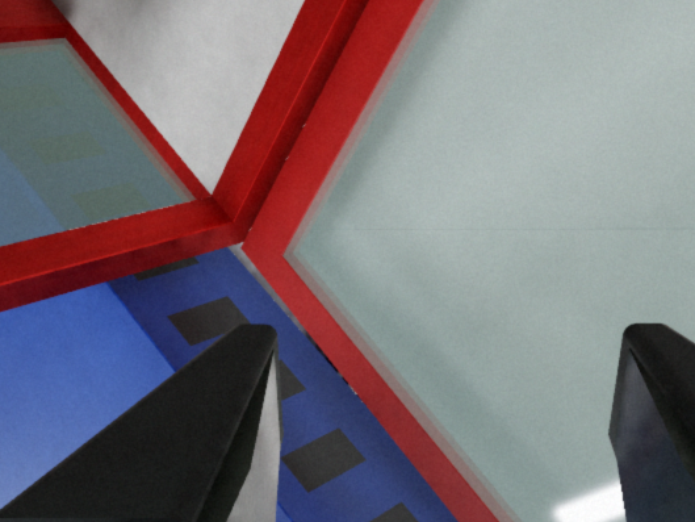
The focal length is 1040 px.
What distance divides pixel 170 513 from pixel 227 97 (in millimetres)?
149

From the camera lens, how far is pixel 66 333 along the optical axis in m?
0.300

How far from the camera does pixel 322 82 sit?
190mm

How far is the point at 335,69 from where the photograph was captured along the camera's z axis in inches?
7.33

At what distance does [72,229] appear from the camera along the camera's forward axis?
18.8 cm

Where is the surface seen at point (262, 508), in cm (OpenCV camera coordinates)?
(-0.6, 1.7, 7.3)

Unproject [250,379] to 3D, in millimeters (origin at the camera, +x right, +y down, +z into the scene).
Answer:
(-7, 8, 74)

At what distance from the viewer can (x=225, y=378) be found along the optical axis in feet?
0.241

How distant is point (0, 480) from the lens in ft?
1.143

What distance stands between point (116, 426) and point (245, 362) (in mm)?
11

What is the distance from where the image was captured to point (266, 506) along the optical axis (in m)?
0.075

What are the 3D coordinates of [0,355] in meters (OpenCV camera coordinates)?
(-0.108, 0.029, 0.330)

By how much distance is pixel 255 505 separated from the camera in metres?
0.069

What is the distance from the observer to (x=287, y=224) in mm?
204
